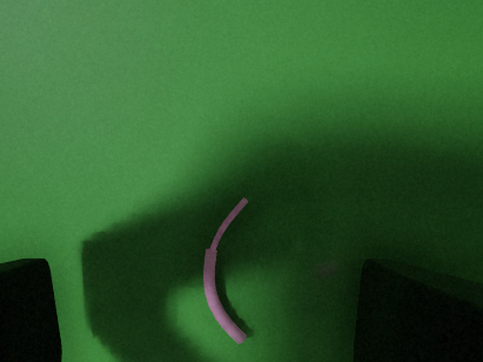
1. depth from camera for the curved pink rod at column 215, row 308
Along the camera's viewing axis, the curved pink rod at column 215, row 308 is 8.1 centimetres out.
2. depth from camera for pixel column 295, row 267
Along the camera's viewing axis, pixel column 295, row 267 is 8.1 centimetres out.
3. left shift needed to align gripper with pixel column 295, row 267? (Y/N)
N
